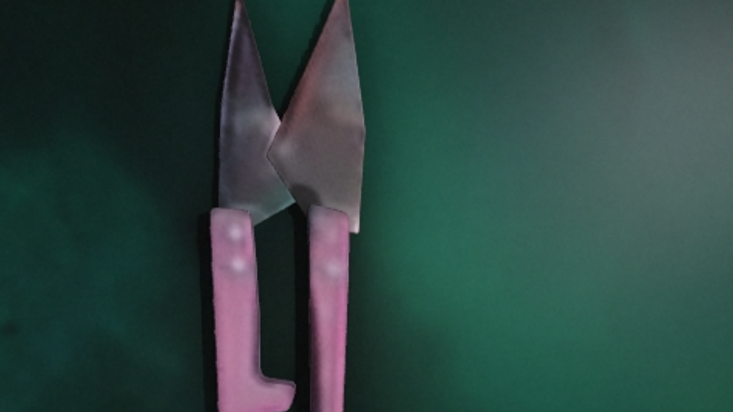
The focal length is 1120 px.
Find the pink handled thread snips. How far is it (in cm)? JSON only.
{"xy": [289, 161], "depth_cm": 20.7}
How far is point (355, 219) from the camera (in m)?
0.206
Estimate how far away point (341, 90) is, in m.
0.206
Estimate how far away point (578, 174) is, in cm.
21.1
